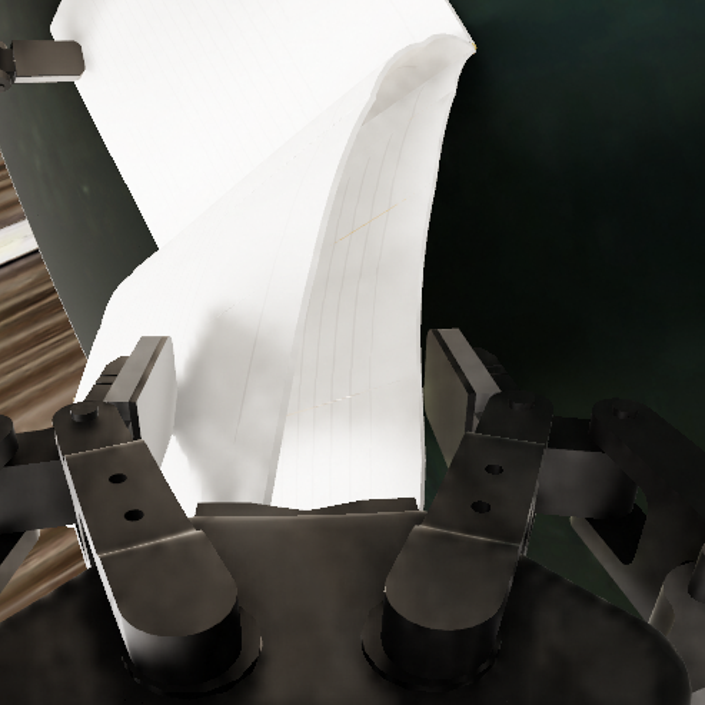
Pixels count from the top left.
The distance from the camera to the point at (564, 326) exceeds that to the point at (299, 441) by 3.6 cm.
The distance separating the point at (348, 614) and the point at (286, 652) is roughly 0.9 cm.
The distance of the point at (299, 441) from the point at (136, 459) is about 7.7 cm.
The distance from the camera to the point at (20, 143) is 40.3 cm.
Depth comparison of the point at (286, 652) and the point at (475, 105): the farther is the point at (475, 105).
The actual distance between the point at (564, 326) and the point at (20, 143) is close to 38.5 cm.
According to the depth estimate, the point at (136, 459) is 8.8 cm from the camera.
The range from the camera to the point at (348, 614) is 7.1 cm.
